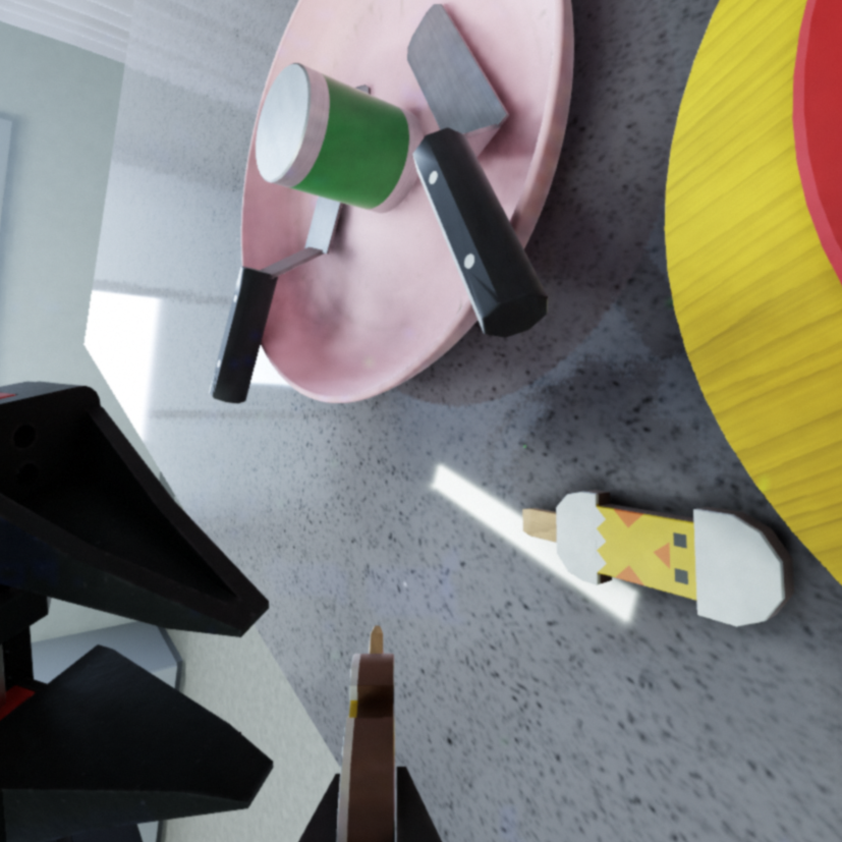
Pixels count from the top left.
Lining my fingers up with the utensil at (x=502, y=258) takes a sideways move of 32 mm right.
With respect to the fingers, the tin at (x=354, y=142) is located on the left.
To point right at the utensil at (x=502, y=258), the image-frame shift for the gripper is up.
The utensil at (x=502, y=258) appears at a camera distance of 147 mm.
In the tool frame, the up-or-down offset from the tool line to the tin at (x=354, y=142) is 137 mm up.
